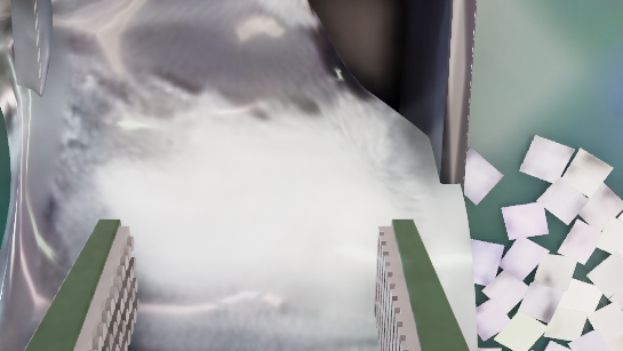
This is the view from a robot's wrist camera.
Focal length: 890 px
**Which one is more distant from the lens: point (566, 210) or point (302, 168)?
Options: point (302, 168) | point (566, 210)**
point (566, 210)

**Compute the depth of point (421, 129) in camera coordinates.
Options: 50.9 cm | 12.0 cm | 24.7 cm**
24.7 cm

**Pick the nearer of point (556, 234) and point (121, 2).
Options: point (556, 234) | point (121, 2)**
point (121, 2)

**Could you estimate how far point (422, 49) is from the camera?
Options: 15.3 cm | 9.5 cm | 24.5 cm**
24.5 cm

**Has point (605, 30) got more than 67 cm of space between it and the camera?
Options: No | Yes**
No

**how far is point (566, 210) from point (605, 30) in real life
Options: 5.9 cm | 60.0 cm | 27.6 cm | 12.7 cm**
5.9 cm

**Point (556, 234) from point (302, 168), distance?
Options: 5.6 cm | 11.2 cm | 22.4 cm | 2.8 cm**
11.2 cm

